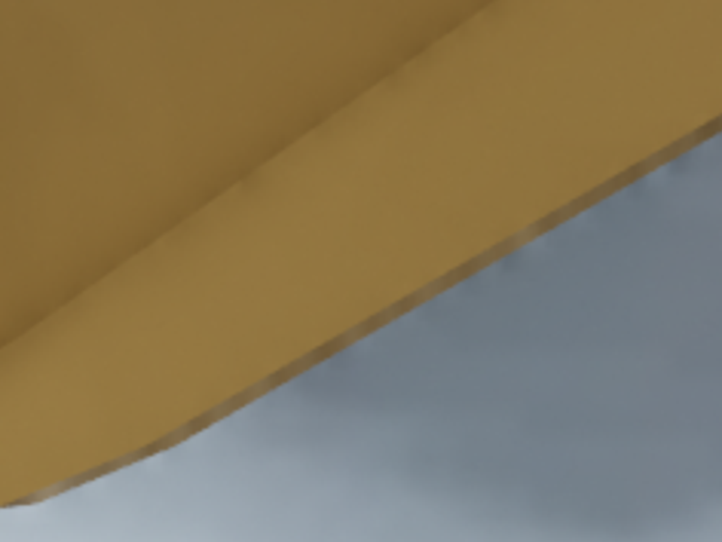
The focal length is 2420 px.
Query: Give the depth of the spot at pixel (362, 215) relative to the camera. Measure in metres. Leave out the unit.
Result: 0.115
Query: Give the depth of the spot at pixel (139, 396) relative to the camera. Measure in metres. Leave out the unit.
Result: 0.116
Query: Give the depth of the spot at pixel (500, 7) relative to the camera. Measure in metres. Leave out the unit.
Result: 0.116
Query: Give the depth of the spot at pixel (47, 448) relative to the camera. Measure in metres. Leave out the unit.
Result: 0.117
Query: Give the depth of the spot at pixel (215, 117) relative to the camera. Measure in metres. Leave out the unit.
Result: 0.117
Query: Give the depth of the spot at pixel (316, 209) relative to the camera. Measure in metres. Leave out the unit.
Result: 0.116
